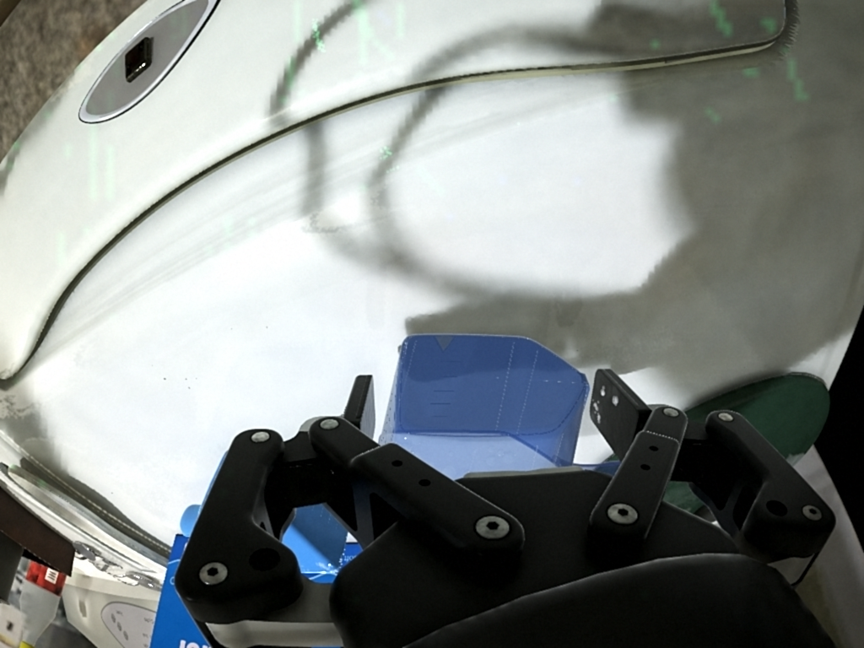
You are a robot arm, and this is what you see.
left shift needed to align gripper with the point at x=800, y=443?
No.

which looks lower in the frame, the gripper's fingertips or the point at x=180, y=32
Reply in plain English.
The gripper's fingertips are lower in the frame.

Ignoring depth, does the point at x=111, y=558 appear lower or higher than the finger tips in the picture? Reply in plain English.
The point at x=111, y=558 is lower in the picture.

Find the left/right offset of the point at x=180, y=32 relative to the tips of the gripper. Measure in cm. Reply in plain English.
I need to move sideways to line up with the point at x=180, y=32, and the move is 12.6cm left.

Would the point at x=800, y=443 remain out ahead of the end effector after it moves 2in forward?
No.

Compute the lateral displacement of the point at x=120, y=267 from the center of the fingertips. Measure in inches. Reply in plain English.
The TCP must translate sideways to align with the point at x=120, y=267, by 6.7in left.

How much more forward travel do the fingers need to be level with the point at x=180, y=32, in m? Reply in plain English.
For the fingertips to be even with the point at x=180, y=32, the arm must advance 0.006m.

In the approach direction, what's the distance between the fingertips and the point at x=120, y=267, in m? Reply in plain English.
For the fingertips to be even with the point at x=120, y=267, the arm must advance 0.016m.

